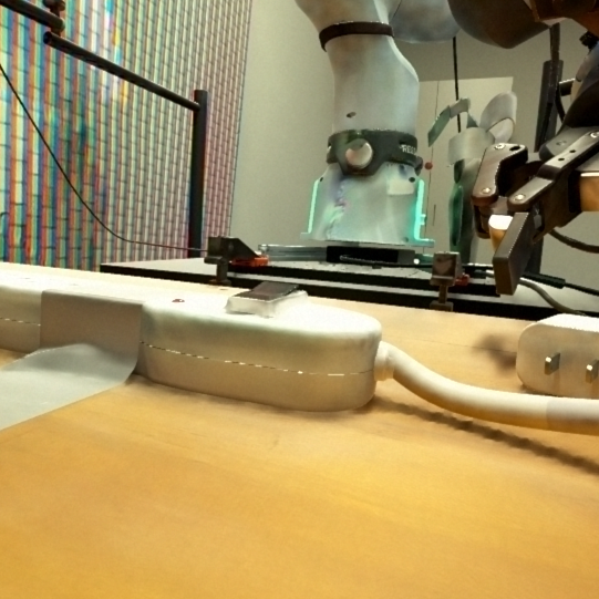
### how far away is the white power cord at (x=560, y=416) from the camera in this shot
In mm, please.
Approximately 129 mm

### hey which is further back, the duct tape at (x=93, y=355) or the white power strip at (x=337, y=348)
The duct tape

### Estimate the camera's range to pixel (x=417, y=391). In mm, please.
Approximately 156 mm

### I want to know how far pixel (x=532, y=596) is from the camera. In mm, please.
Approximately 79 mm

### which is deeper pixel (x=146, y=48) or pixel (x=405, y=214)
Pixel (x=146, y=48)

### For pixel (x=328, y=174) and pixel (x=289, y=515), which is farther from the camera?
Pixel (x=328, y=174)

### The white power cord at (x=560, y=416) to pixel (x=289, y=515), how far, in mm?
Approximately 79 mm

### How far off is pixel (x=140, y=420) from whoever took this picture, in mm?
Approximately 138 mm

